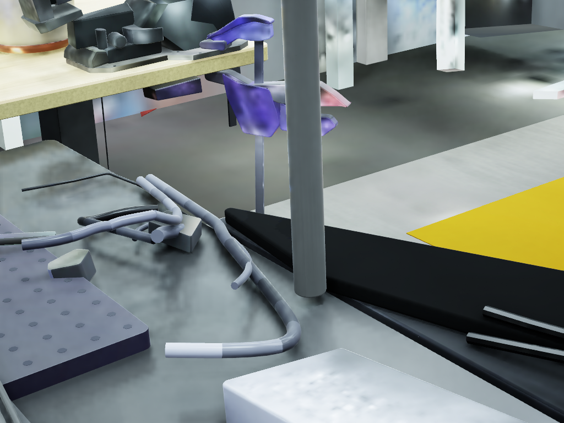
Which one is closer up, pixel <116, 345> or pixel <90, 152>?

pixel <116, 345>

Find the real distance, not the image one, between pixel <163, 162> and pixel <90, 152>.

about 1.51 meters

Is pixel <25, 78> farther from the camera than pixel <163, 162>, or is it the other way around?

pixel <163, 162>

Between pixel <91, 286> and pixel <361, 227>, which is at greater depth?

pixel <361, 227>

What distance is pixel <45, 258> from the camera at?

about 0.87 meters

